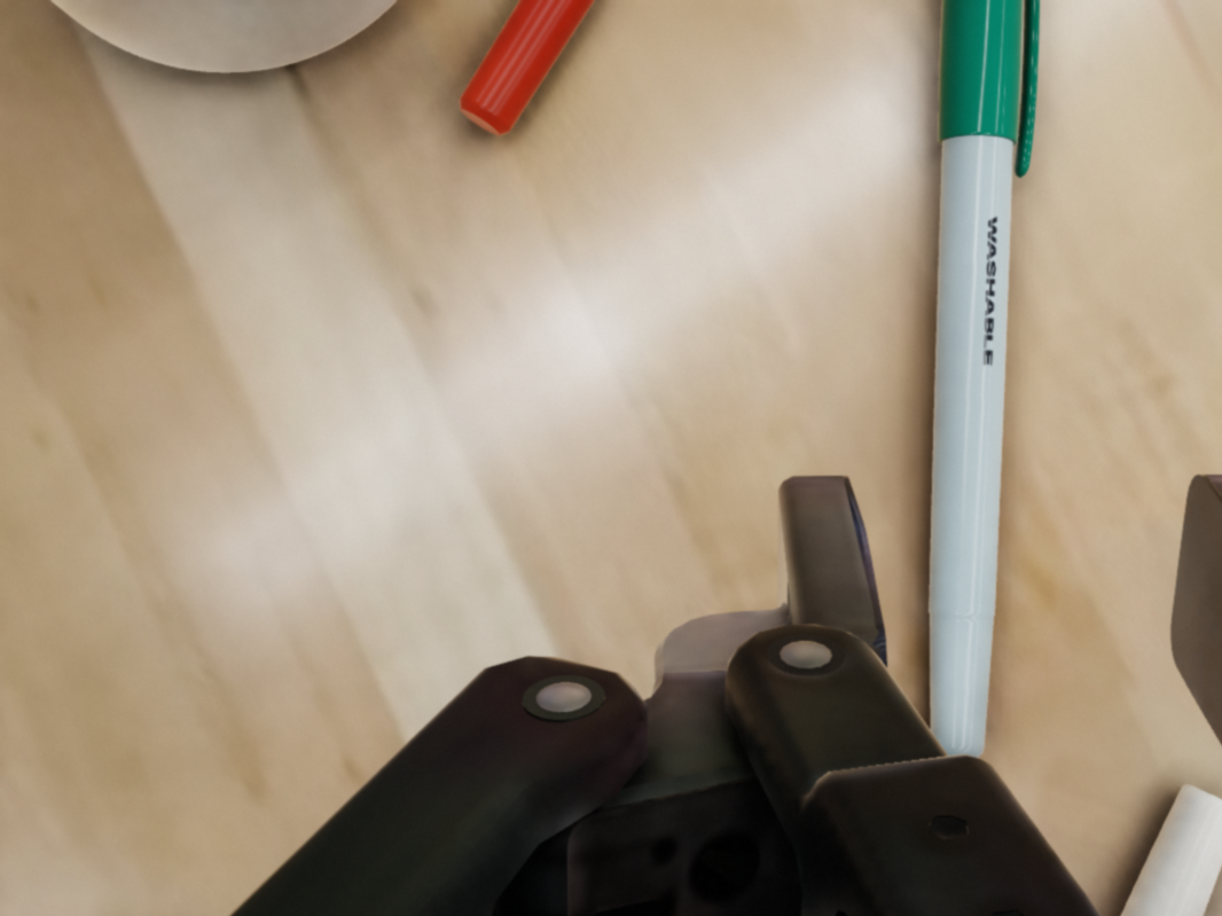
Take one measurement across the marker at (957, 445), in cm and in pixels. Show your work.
True size ≈ 1.0 cm
Opposite edges: (933, 445), (1001, 447)
Size in pixels = √((1001 - 933)² + (447 - 445)²) = 68 px
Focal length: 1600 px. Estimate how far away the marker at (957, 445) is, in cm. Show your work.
Distance = focal length · true size / size in pixels = 1600 · 1.0 / 68 = 23.5 cm
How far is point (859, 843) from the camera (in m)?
0.092
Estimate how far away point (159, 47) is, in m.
0.223
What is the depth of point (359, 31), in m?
0.235
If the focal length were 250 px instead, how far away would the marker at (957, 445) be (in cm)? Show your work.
Distance = focal length · true size / size in pixels = 250 · 1.0 / 68 = 3.7 cm
